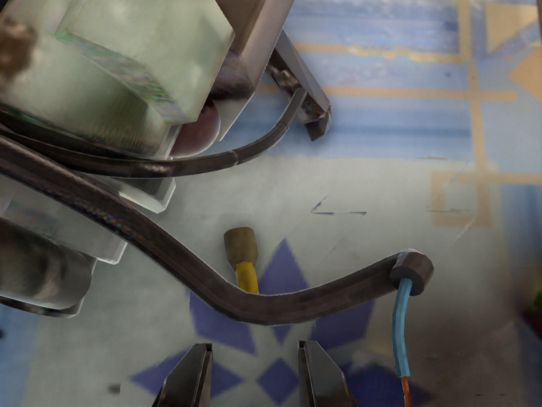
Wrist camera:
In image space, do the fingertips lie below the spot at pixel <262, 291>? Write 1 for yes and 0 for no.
1
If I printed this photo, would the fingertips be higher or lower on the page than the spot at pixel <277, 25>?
lower
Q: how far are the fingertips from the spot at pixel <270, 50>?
~3.2 inches
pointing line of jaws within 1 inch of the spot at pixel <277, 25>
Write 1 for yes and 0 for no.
0
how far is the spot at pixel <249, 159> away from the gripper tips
~2.0 inches
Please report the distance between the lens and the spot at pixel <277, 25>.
~5.7 inches
